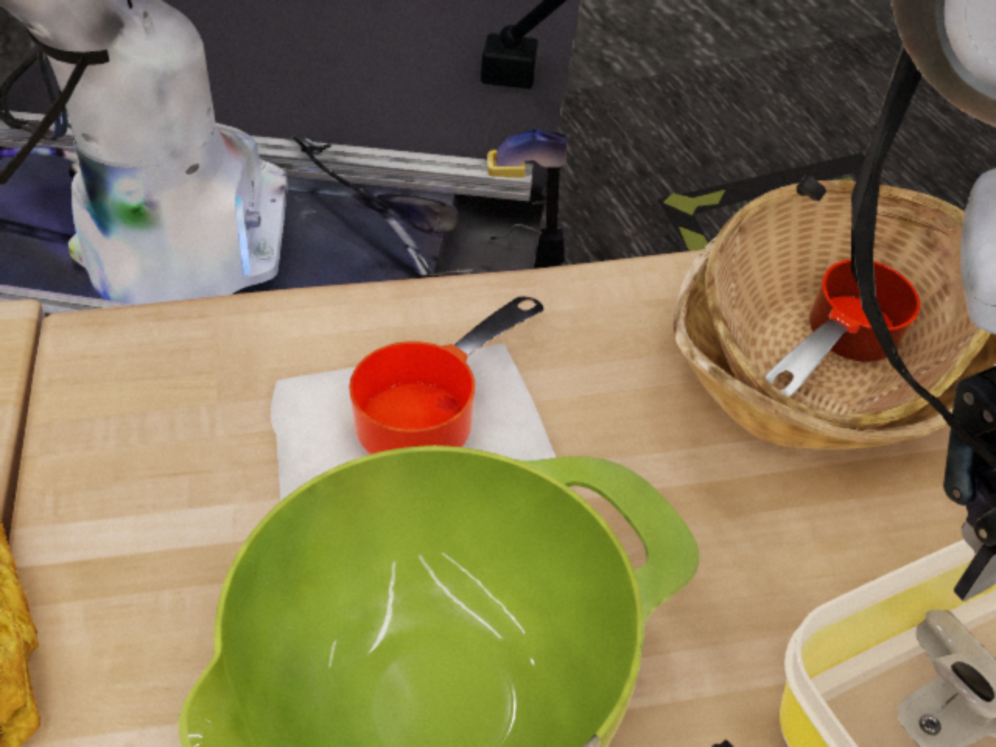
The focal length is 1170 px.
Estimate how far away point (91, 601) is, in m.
0.612
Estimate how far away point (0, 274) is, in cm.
104.6
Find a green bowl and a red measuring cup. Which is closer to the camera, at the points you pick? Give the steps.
Green bowl: pixel (333, 612), depth: about 58.8 cm
Red measuring cup: pixel (428, 391), depth: about 71.6 cm
Comparison: 58.8 < 71.6
Closer: green bowl
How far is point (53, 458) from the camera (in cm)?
67.9
